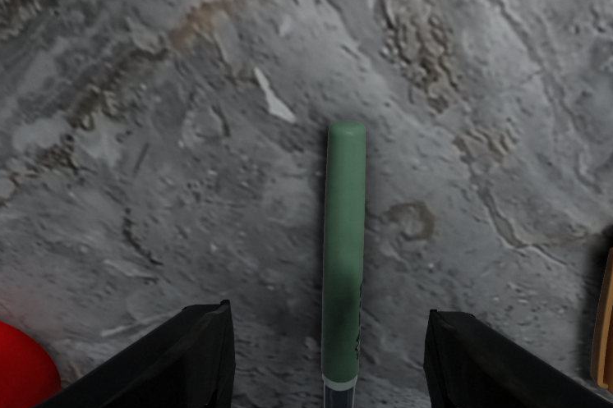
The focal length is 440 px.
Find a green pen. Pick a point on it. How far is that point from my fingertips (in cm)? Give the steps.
Where the fingertips would meet: pixel (329, 343), depth: about 7.8 cm
Green pen: pixel (343, 162), depth: about 10.7 cm
Ahead = object depth - fingertip depth = 10.7 - 7.8 = 2.9 cm
Right of the fingertips: about 0.4 cm
Down from the fingertips: about -3.4 cm
Total distance = sqrt(ahead^2 + right^2 + down^2) = sqrt(2.9^2 + 0.4^2 + (-3.4)^2) = 4.5 cm
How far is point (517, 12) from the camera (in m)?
0.10
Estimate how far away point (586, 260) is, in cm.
12.7
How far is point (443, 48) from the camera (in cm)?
10.5
